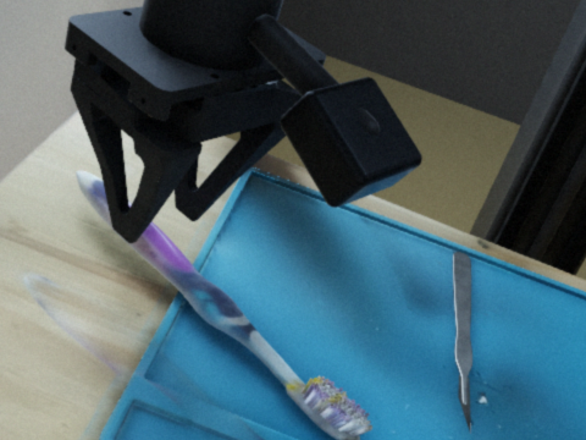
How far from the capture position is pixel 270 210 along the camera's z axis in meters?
0.545

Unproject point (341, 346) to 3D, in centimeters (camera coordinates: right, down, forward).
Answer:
(2.3, 6.1, 46.5)

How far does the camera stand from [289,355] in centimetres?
44.9

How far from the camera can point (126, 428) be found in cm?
38.3

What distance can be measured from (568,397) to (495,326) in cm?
5.3

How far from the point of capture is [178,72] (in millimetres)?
380

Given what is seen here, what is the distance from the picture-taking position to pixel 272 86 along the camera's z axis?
1.364ft

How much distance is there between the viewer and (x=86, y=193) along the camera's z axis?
1.586 feet

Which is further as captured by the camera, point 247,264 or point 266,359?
point 247,264

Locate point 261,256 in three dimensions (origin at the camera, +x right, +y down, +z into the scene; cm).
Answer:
(-1.7, 1.9, 50.7)

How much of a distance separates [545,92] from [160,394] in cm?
68.2

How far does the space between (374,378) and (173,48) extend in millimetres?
180

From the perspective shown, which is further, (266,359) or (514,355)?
(514,355)

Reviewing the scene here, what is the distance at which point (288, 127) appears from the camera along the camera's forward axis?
0.366 metres

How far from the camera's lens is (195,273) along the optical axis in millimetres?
456

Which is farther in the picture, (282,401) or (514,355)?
(514,355)

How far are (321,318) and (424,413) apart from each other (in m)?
0.070
